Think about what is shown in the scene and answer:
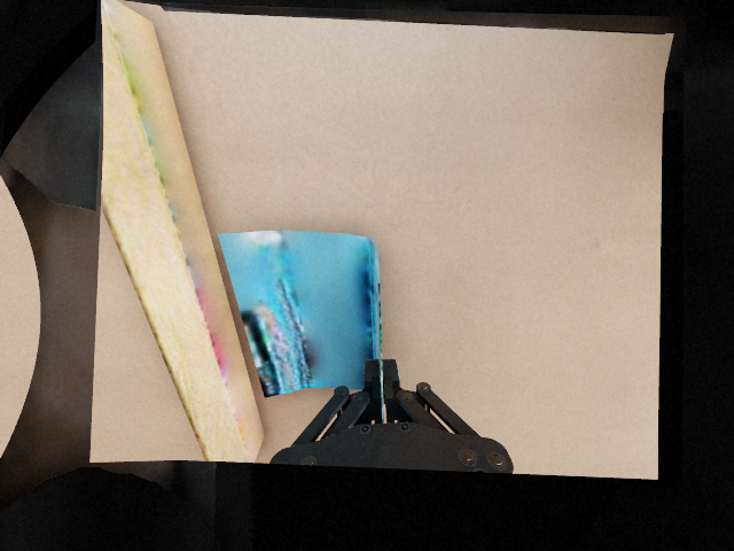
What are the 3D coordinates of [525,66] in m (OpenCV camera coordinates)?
(0.077, -0.101, 0.140)

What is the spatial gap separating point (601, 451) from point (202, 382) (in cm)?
31.9

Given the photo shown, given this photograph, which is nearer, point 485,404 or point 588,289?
point 588,289

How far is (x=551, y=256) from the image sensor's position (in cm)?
17.7

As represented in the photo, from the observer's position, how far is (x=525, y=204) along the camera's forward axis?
0.542 feet

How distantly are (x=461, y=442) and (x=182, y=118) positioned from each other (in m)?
0.199

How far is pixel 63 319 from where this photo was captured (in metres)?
0.013

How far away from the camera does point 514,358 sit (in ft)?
0.681

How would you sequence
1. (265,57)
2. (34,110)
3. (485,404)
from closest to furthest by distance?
1. (34,110)
2. (265,57)
3. (485,404)

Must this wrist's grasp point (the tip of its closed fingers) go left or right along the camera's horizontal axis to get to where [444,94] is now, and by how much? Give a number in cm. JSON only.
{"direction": "right", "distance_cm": 3.0}

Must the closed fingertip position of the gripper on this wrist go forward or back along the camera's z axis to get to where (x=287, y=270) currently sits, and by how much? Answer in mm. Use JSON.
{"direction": "back", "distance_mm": 18}

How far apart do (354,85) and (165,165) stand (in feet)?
0.323

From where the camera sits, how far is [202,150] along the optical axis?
6.06 inches

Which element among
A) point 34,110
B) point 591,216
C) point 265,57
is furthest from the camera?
point 591,216

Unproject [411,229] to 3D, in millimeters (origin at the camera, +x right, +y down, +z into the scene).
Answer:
(26, -27, 171)

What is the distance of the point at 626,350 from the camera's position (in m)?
0.205

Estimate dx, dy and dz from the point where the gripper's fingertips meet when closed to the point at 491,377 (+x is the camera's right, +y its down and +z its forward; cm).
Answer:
(8.4, 2.3, 3.7)

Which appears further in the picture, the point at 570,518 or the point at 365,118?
the point at 365,118

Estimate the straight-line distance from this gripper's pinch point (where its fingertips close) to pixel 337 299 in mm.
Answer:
47

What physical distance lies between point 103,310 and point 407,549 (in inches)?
9.76

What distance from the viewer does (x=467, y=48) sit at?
0.450 ft

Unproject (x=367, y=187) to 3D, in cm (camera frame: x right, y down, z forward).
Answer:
(0.0, -4.9, 16.1)

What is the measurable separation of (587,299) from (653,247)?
0.150 feet

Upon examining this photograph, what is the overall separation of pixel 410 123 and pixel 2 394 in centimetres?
34.9

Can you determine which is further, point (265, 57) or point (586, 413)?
point (586, 413)

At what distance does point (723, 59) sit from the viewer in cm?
1.4

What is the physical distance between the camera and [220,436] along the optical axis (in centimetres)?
19.6
